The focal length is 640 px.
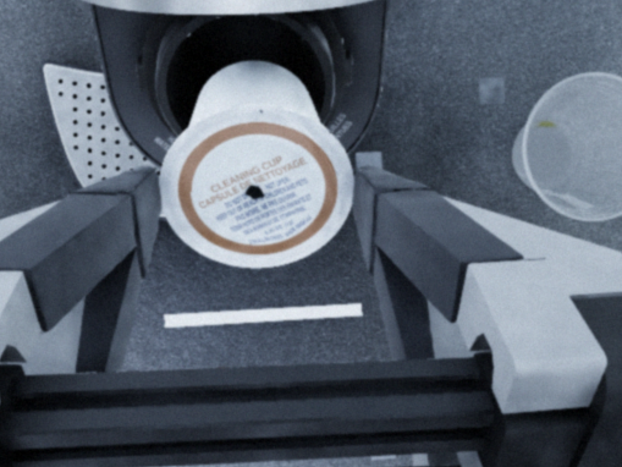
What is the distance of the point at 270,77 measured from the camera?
181mm

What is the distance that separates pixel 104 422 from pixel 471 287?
5.4 cm

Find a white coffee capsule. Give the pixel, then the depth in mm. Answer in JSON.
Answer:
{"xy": [297, 185], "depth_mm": 169}

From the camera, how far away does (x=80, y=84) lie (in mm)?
435

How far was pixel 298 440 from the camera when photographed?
0.093 meters

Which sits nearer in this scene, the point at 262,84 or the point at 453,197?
the point at 262,84

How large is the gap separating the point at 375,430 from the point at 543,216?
1.462 ft

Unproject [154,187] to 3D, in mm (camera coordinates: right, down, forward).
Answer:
(-39, -11, 160)

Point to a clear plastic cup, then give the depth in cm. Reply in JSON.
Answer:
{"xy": [599, 148], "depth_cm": 47.7}

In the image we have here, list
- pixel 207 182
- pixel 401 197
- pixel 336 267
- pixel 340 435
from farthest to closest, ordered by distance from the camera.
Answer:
pixel 336 267, pixel 207 182, pixel 401 197, pixel 340 435

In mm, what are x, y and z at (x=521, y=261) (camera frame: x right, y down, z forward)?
(31, 4, 94)

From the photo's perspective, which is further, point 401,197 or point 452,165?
point 452,165

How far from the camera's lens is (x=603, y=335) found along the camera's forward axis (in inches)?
3.29

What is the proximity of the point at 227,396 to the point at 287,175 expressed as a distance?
3.30 inches

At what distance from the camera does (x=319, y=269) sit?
0.487 meters

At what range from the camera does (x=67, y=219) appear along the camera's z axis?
0.378ft

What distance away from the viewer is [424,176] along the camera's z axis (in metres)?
0.490

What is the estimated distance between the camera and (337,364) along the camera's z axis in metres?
0.094

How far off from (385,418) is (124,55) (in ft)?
0.528
